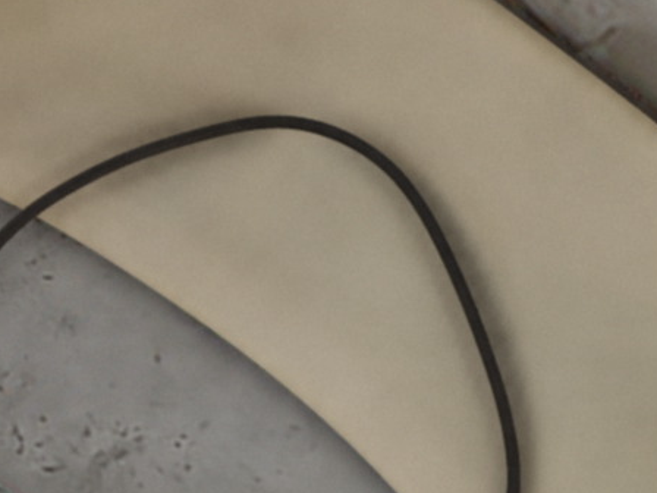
Distance of the black power cord at (471,311) relative to the spot at pixel (404,484)?
[1] 4.5 centimeters
[2] 6.6 centimeters
[3] 3.0 centimeters
2

Looking at this photo, what's the depth of the black power cord at (471,311)?
[1] 100.2 centimeters
[2] 42.6 centimeters
[3] 65.4 centimeters
2

Depth reading at the spot at pixel (144,40)?
[1] 29.1 centimeters
[2] 43.9 centimeters
2

Work out how far the spot at pixel (486,483) is from the camera's viewpoint.
[1] 20.8 centimeters
[2] 44.2 centimeters
2

Work out how far the spot at pixel (458,470) is from the camera's viewpoint.
[1] 44.4 centimeters
[2] 30.4 centimeters
[3] 94.6 centimeters
[4] 64.8 centimeters
1

How far does the spot at pixel (235,59) lie from the point of view of this shot?
[1] 43.6 centimeters
[2] 22.2 centimeters
1

Guess how far the spot at pixel (68,9) is from the lens.
[1] 301.1 centimeters
[2] 44.0 centimeters
[3] 158.6 centimeters
[4] 83.6 centimeters
2

